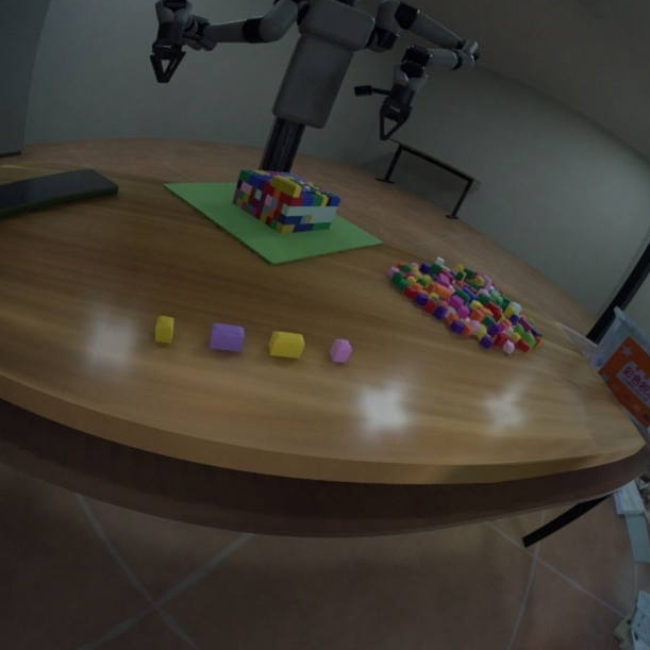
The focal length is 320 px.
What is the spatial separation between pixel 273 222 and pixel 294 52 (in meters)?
0.798

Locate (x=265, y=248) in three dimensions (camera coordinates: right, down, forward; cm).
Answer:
(-5.0, -6.4, 26.2)

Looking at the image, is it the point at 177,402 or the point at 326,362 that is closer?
the point at 177,402

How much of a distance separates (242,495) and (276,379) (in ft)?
0.192

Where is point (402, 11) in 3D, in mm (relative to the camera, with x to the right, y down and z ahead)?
(229, -918, 612)

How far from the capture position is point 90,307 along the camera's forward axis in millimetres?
143

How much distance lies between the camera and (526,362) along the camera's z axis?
0.282 meters

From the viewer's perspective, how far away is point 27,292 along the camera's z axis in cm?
13.0

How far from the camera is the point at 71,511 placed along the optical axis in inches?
14.03

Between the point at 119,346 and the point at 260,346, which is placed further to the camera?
the point at 260,346

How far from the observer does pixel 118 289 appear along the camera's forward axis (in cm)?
16.3

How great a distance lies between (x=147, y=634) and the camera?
26.2 cm

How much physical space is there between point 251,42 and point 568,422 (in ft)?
3.503

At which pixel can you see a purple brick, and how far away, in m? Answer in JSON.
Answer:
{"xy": [235, 339], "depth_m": 0.156}

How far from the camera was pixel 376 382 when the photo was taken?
0.594 feet

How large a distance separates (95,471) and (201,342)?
3.28 inches

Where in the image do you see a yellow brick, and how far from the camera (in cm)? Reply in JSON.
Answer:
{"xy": [295, 346], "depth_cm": 16.7}

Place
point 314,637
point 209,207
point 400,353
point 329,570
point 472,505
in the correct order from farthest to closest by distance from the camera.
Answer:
point 329,570
point 314,637
point 209,207
point 400,353
point 472,505

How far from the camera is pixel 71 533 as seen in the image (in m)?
0.328
